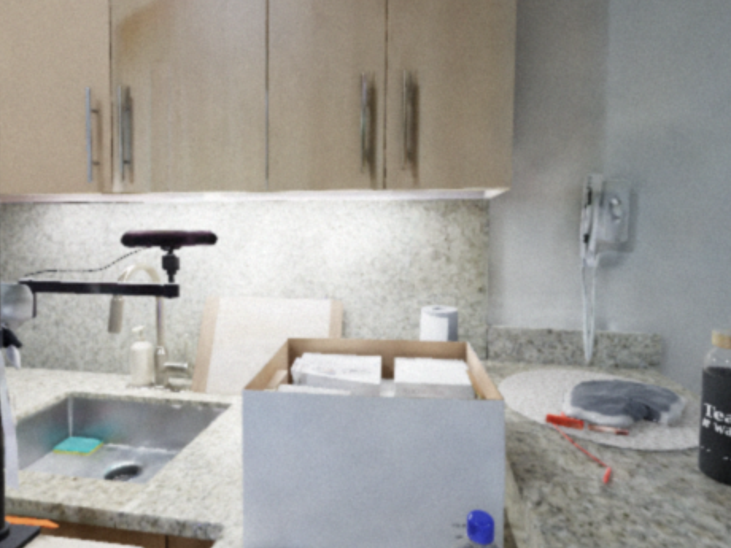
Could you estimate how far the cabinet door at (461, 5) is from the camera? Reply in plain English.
The distance between the camera and the cabinet door at (461, 5) comes out to 91.7 centimeters.
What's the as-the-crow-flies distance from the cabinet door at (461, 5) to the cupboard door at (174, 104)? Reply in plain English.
The cabinet door at (461, 5) and the cupboard door at (174, 104) are 71.7 centimeters apart.
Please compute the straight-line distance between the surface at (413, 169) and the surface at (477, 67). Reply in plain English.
The direct distance between the surface at (413, 169) and the surface at (477, 67) works out to 25.7 centimeters.
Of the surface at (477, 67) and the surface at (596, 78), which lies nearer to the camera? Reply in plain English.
Comparing how far the surface at (477, 67) and the surface at (596, 78) are from the camera, the nearer is the surface at (477, 67).
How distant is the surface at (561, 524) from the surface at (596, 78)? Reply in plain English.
The segment joining the surface at (596, 78) and the surface at (561, 524) has a length of 113.6 centimeters.
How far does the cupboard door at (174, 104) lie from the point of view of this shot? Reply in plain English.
Looking through the camera, the cupboard door at (174, 104) is about 102.5 centimeters away.
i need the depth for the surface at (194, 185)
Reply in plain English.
The distance between the lens and the surface at (194, 185) is 103.9 centimeters.
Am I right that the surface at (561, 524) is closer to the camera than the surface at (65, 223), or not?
Yes.
